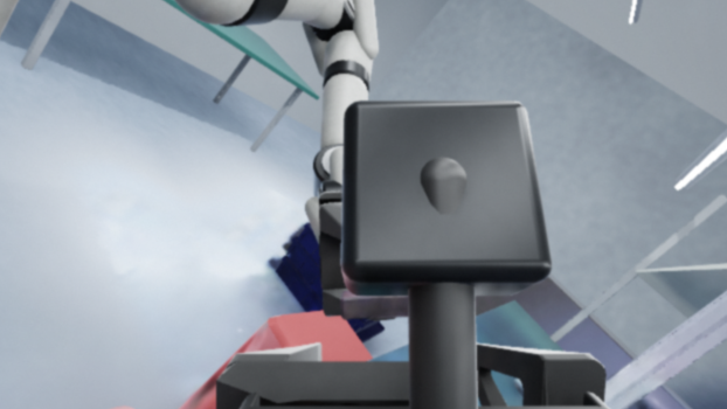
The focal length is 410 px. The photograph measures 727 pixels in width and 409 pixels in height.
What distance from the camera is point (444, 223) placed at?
8.0cm

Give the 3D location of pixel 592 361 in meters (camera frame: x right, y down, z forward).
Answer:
(0.073, 0.050, 0.128)

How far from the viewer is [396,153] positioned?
0.282 feet

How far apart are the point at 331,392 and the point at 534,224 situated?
7.5 centimetres

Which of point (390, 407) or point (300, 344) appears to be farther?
point (300, 344)

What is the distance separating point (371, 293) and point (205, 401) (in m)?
1.133

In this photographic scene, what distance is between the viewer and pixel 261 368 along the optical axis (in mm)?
124

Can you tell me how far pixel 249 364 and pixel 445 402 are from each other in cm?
7.2

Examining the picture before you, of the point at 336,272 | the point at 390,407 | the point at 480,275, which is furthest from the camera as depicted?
the point at 336,272

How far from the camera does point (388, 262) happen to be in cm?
7.7

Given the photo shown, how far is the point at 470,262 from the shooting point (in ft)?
0.254

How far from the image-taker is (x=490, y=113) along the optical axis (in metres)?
0.090

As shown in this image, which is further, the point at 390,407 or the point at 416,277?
the point at 390,407

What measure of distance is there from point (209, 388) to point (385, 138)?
3.720ft

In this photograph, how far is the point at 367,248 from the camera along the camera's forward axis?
0.078 m

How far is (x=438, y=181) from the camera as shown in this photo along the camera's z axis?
82 millimetres

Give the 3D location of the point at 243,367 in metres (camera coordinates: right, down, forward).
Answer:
(-0.037, 0.050, 0.124)
